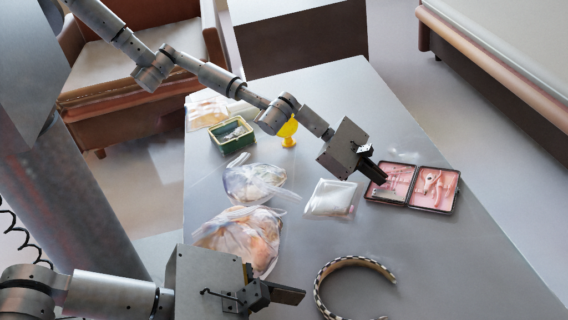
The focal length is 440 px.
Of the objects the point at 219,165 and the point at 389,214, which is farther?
the point at 219,165

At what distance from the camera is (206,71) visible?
1.091 metres

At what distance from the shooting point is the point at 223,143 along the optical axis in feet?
4.239

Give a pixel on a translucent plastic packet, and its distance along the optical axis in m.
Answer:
(329,203), 1.072 m

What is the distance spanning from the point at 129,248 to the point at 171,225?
2.612 ft

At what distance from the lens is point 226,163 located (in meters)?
1.291

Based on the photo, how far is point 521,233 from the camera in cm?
147.0

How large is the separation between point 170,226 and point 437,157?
110.5cm

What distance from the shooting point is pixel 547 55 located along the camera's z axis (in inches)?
61.03

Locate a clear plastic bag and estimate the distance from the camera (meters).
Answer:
[244,180], 1.111 meters

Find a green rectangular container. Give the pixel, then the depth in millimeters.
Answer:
[244,140], 1323 millimeters

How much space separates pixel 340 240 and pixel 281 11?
1390 mm

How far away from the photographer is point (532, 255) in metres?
1.394

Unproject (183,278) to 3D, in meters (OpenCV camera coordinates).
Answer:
(-0.110, 0.129, 0.480)

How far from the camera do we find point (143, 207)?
1.907 m

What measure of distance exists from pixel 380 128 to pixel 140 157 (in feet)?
4.500

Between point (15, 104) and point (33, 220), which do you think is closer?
point (15, 104)

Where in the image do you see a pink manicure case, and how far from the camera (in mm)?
(448, 205), 1010 mm

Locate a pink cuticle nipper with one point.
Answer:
[427,186]

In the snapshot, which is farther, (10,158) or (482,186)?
(482,186)

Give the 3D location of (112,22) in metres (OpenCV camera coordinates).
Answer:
(-0.417, -0.334, 1.070)

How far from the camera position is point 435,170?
1109mm
